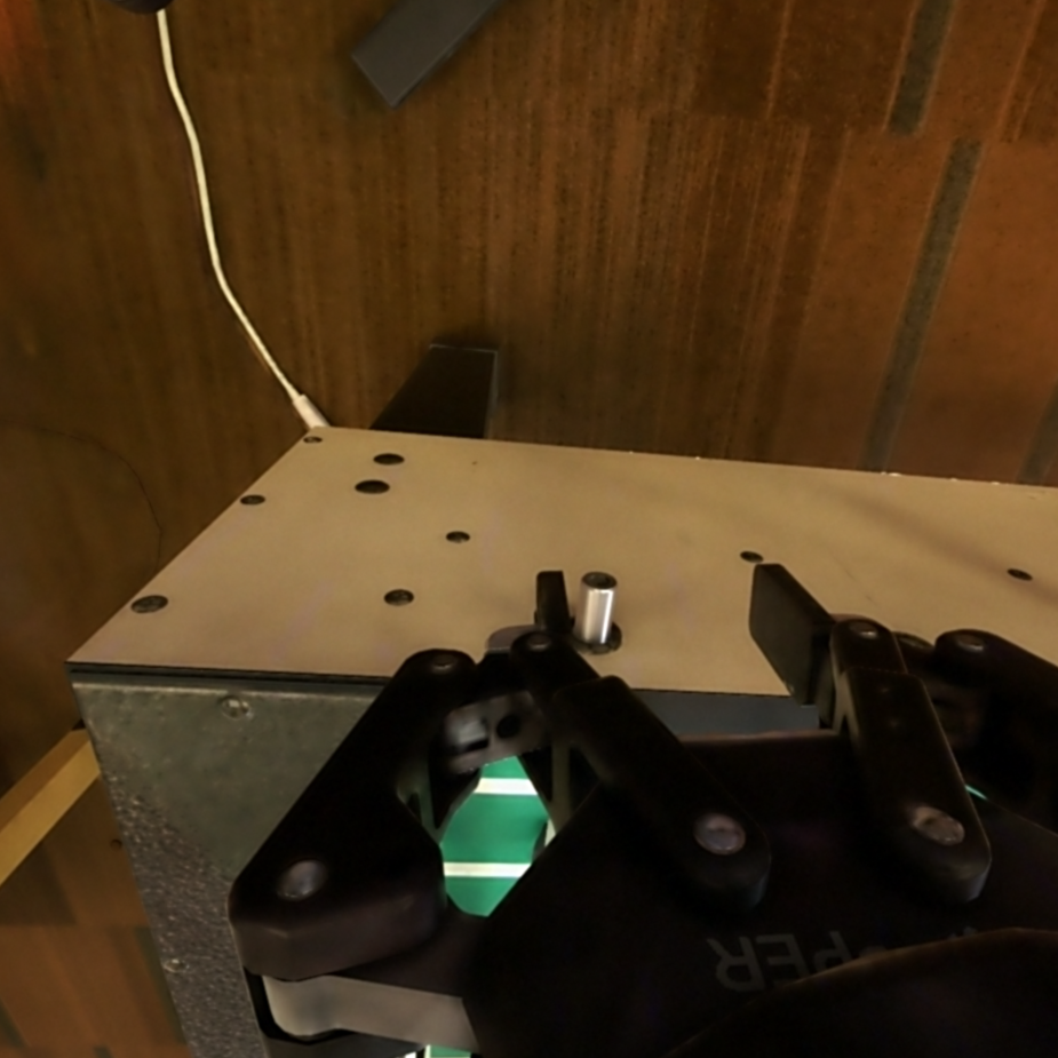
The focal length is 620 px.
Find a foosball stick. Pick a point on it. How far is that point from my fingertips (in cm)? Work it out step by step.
Where the fingertips would meet: at (655, 594), depth: about 17.3 cm
Foosball stick: at (599, 586), depth: about 25.4 cm
Ahead = object depth - fingertip depth = 25.4 - 17.3 = 8.1 cm
Right of the fingertips: about -1.1 cm
Down from the fingertips: about 0.4 cm
Total distance = sqrt(ahead^2 + right^2 + down^2) = sqrt(8.1^2 + (-1.1)^2 + 0.4^2) = 8.2 cm
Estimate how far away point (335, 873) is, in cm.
7.2
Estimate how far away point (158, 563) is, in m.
1.16
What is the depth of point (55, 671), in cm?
125.4
